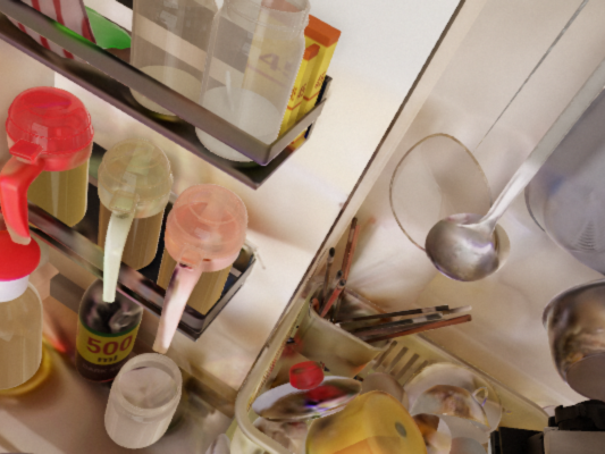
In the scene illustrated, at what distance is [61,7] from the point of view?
14.24 inches

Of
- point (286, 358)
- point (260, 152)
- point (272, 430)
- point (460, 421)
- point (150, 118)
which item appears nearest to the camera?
point (260, 152)

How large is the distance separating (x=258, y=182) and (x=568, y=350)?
0.411 m

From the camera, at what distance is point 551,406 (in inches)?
34.63

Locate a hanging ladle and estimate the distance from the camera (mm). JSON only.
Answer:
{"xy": [488, 247], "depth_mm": 515}

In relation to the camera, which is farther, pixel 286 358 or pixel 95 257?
pixel 286 358

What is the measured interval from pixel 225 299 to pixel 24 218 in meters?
0.212

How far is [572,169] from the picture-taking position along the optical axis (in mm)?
497

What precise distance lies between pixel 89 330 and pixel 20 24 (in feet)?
1.200

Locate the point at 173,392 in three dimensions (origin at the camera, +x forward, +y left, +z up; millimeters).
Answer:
(660, 178, -227)

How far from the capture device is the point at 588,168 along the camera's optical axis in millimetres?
481

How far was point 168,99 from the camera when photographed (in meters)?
0.365

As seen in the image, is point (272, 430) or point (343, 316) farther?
point (343, 316)

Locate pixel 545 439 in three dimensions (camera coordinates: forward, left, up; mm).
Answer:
(414, -217, -190)

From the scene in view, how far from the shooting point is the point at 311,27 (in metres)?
0.357

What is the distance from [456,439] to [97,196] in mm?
622

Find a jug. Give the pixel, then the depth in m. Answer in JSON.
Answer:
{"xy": [50, 170], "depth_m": 0.479}

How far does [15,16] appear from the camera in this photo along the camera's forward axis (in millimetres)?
388

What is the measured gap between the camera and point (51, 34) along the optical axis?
0.382 metres
